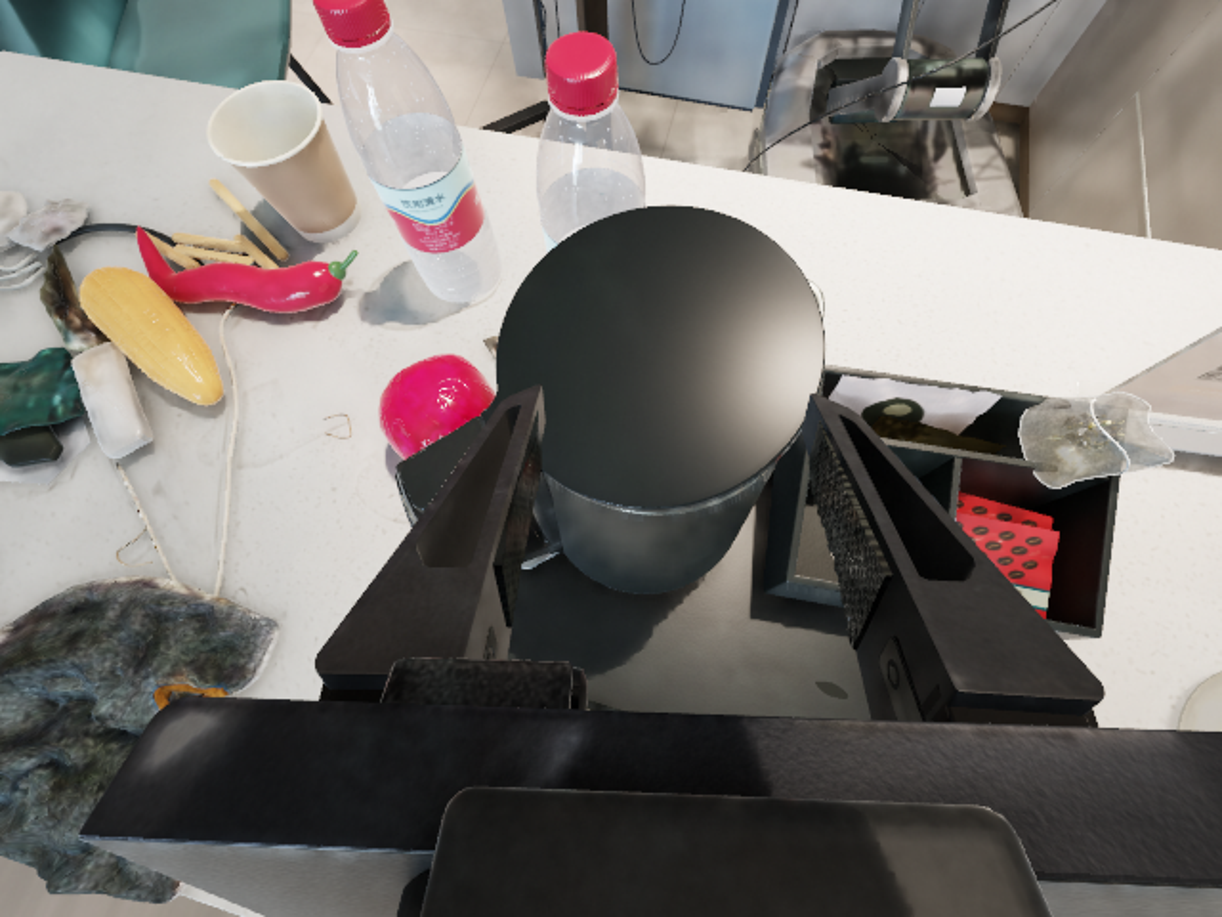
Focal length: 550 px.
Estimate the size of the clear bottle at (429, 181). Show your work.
Real size: about 17.2 cm
Endpoints: (362, 47), (485, 293)
Size in the image = sqrt((485 - 362)^2 + (293 - 47)^2) = 275 px
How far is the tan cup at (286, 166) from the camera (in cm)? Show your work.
Real size: about 7.1 cm
Endpoints: (260, 194), (326, 125)
Size in the image = sqrt((326 - 260)^2 + (194 - 125)^2) = 95 px
Distance from the camera = focal length * real size / size in the image = 550 * 7.1 / 95 = 41.1 cm
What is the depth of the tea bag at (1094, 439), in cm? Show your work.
Real size: about 4.3 cm
Endpoints: (1085, 395), (1103, 477)
Size in the image = sqrt((1103 - 1085)^2 + (477 - 395)^2) = 84 px
Distance from the camera = focal length * real size / size in the image = 550 * 4.3 / 84 = 28.2 cm
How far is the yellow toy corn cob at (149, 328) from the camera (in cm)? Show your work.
Real size: about 13.0 cm
Endpoints: (92, 271), (220, 399)
Size in the image = sqrt((220 - 92)^2 + (399 - 271)^2) = 181 px
Distance from the camera = focal length * real size / size in the image = 550 * 13.0 / 181 = 39.5 cm
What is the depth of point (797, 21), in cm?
140.9
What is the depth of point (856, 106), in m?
1.157
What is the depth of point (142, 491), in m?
0.394
